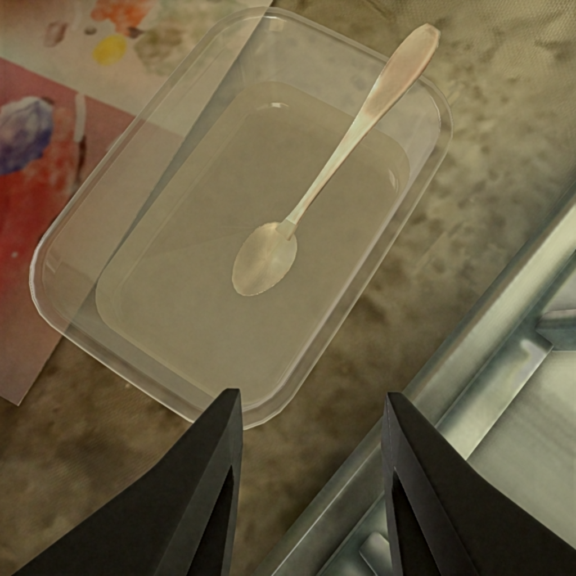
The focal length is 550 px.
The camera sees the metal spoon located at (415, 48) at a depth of 0.202 m.
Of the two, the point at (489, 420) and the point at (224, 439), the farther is the point at (489, 420).
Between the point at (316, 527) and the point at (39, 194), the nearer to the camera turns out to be the point at (316, 527).
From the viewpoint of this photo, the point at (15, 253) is 0.251 m away.
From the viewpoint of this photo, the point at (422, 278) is 0.240 m away.
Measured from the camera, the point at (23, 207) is 0.257 m away.
